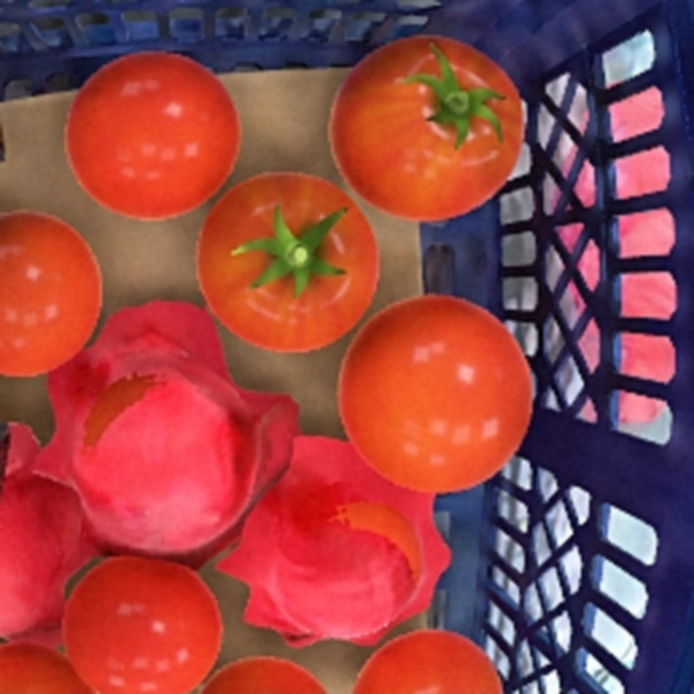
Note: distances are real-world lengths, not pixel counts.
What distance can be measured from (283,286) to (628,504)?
0.124 meters

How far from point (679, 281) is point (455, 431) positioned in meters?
0.084

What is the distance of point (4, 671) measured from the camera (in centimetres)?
18.8

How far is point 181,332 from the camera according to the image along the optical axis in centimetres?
21.7

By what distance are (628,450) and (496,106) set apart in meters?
0.117

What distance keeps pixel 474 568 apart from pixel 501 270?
0.136m

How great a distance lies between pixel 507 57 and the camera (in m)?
0.231

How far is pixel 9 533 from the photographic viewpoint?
18.9cm

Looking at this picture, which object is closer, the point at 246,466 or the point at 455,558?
the point at 246,466

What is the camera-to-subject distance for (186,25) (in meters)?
0.230

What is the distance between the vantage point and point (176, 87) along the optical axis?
18.1 centimetres

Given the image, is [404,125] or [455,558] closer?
[404,125]

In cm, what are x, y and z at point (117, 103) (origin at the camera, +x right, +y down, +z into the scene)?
(-7.0, -7.7, 17.6)

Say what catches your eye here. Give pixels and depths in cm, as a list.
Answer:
- red tomato (39,321): 18.0 cm

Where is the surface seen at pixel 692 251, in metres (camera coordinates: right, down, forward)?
(0.090, -0.024, 0.145)

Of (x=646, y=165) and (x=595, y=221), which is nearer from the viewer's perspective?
(x=595, y=221)

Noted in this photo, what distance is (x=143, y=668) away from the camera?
0.187m

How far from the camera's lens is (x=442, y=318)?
20.6 centimetres
